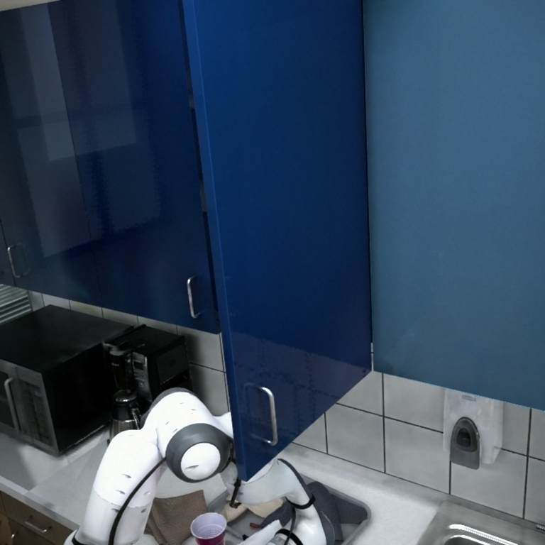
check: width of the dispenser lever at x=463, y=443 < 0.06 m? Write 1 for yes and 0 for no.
0
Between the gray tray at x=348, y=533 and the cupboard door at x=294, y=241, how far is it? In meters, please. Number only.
1.0
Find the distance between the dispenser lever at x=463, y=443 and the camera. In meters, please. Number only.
1.6
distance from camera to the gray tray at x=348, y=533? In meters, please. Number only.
1.7
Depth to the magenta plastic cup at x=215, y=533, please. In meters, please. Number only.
1.6
